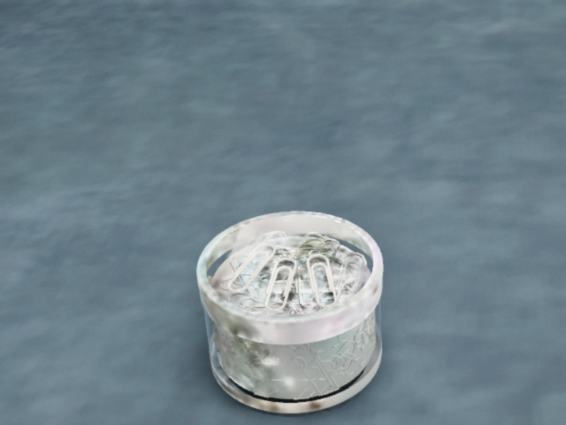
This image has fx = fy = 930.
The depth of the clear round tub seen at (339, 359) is 280 mm.
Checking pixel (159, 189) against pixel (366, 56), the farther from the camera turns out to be pixel (366, 56).
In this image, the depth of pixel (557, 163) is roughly 405 mm.
